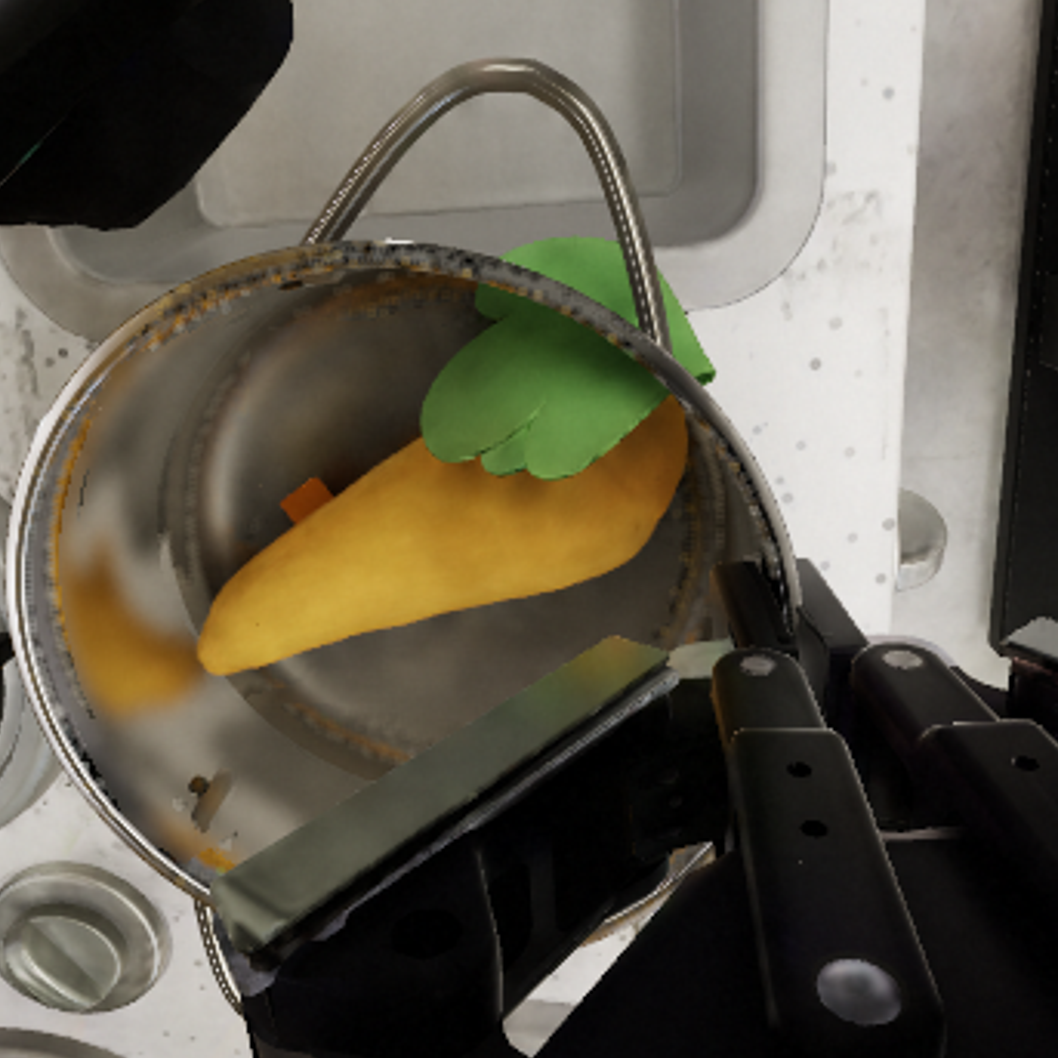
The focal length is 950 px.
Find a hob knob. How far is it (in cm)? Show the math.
Pixel: (60, 936)
Opposite edges: (9, 927), (116, 981)
Size in pixels = √((116 - 9)² + (981 - 927)²) = 120 px
Physical size ≈ 3.4 cm
Depth = focal length × physical size / size in pixels = 950 × 3.4 / 120 = 26.9 cm
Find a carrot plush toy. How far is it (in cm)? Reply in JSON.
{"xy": [581, 427], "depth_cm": 14.5}
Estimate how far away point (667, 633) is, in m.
0.214
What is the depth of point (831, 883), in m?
0.078
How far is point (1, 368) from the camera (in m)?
0.226
